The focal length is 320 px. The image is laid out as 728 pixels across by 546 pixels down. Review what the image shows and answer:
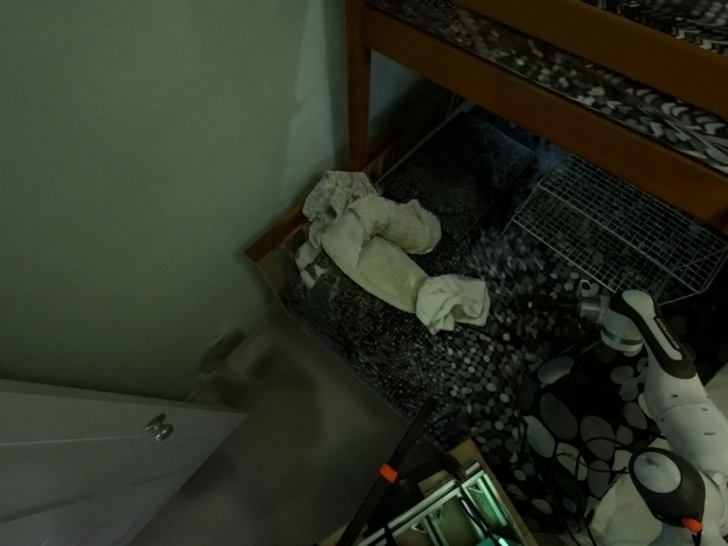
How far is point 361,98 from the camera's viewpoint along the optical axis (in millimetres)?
1063

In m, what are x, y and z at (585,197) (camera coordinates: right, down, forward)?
(1.041, -0.354, 1.483)

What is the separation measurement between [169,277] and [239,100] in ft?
2.06

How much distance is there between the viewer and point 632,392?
43.39 inches

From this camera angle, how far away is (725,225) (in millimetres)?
635

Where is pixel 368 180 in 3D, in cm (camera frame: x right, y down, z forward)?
(1.7, -37.5, 127.2)

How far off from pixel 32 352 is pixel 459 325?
1.32m

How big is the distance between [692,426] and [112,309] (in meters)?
1.49

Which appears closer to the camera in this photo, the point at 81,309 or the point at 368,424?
the point at 81,309

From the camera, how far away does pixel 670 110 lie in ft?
1.90

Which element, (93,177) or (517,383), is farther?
(517,383)

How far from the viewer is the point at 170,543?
1.51m

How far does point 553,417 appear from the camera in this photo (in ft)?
3.44

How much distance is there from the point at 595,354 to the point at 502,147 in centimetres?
98.7

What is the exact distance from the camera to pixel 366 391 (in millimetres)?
1828

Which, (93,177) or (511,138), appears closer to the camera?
(93,177)

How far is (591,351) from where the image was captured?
1114 millimetres
